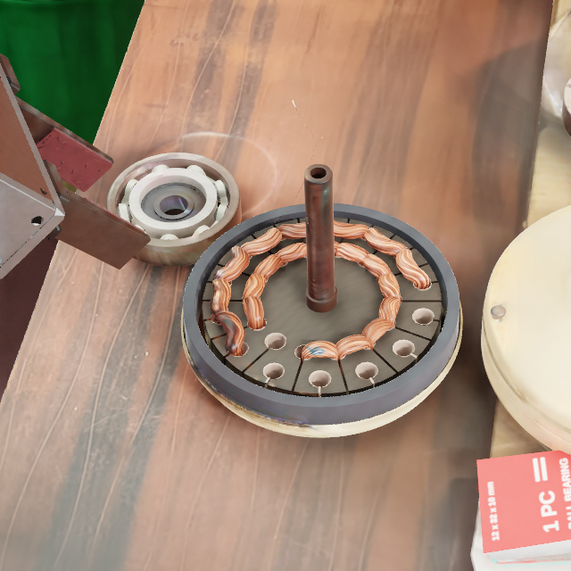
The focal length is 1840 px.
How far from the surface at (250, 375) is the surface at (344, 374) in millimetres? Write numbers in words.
Fifty millimetres.

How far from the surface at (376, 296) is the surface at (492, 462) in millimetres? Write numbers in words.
One hundred eighteen millimetres.

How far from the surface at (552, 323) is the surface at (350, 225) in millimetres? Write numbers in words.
One hundred thirty-nine millimetres.

